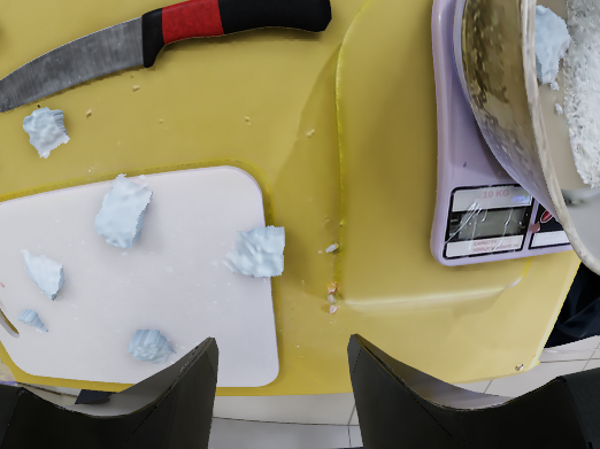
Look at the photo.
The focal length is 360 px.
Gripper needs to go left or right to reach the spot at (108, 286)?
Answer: left
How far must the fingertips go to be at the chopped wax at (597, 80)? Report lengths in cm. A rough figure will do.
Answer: ~23 centimetres
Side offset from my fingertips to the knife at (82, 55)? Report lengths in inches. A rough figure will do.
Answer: 5 inches to the left
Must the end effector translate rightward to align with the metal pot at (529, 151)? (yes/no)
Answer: yes
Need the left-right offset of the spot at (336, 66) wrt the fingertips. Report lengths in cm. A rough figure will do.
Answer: 3 centimetres to the right
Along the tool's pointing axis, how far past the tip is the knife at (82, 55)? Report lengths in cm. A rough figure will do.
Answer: ~15 centimetres
